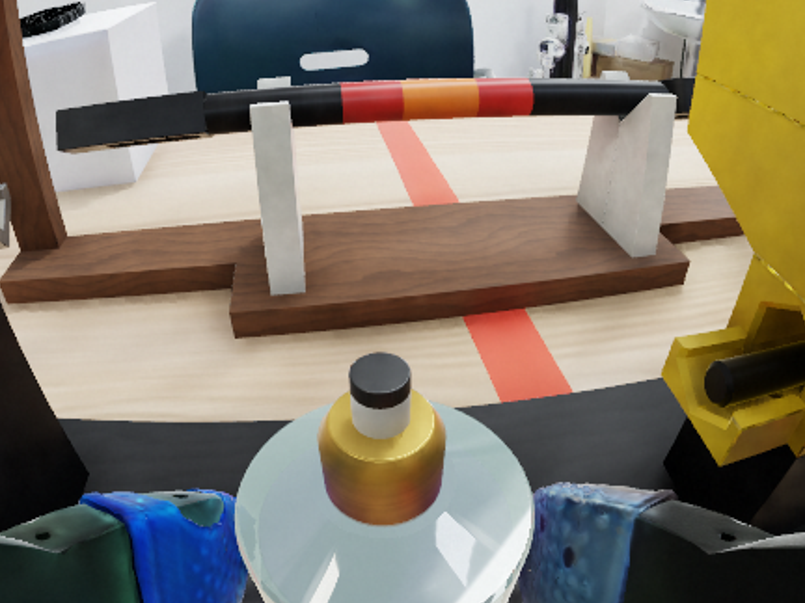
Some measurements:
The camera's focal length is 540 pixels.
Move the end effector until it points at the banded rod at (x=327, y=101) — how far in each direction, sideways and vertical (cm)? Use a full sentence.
The alignment correction needed for the banded rod in the gripper frame is 1.7 cm to the left and 8.6 cm up.
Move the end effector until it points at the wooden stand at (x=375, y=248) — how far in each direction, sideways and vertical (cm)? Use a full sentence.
The alignment correction needed for the wooden stand at (x=375, y=248) in the gripper frame is 0.4 cm to the left and 4.5 cm up.
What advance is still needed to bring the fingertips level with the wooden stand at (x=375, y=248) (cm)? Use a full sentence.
The wooden stand at (x=375, y=248) lies ahead of the gripper tips, along the gripper axis, by 9.1 cm.
